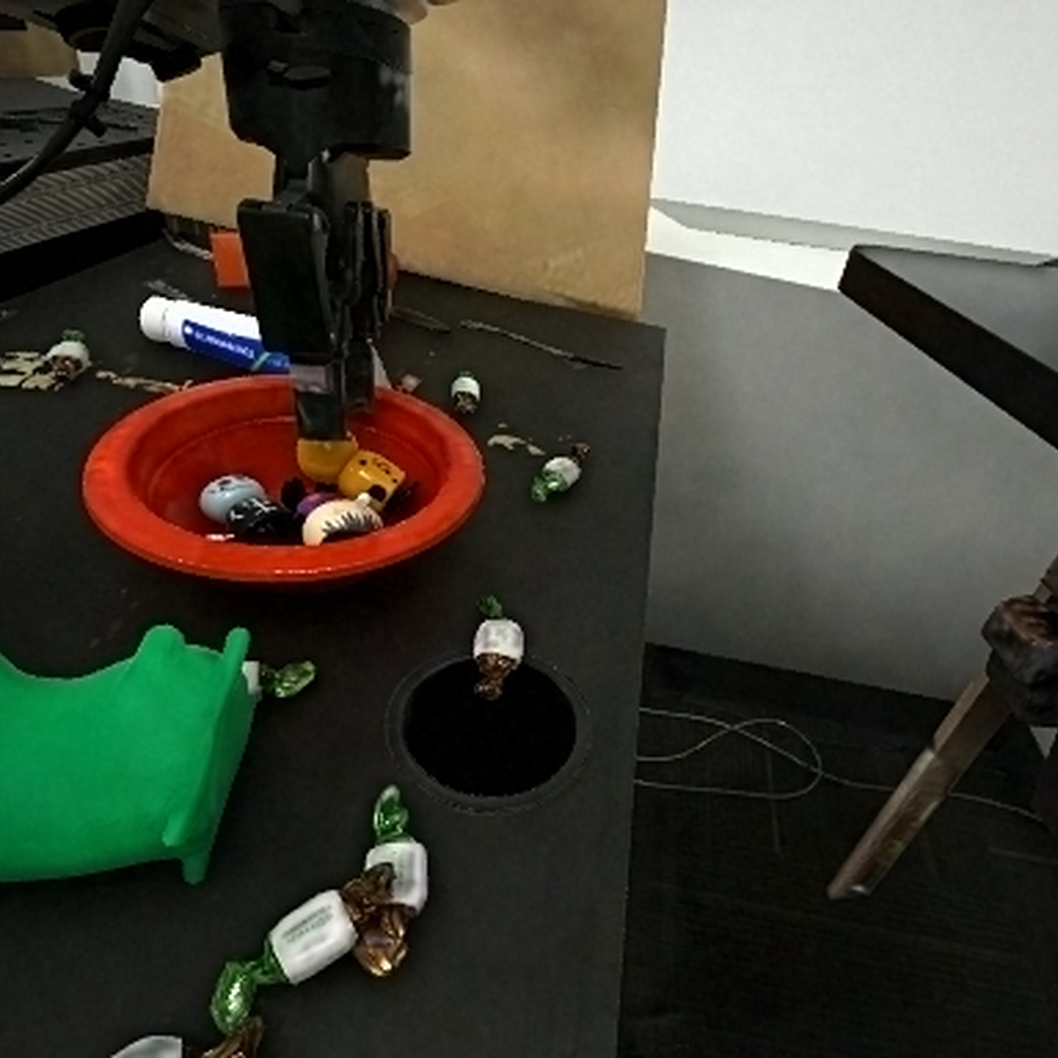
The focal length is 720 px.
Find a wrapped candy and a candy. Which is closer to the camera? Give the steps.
Wrapped candy: pixel (332, 921), depth ~ 21.6 cm
Candy: pixel (389, 819), depth ~ 25.0 cm
Compare the depths: 21.6 < 25.0
Answer: wrapped candy
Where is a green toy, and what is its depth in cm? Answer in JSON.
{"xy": [26, 797], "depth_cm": 20.4}
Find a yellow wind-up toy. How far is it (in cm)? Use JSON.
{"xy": [378, 494], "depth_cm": 36.7}
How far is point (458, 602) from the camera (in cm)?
35.9
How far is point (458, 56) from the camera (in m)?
0.733
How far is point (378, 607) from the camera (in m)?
0.347
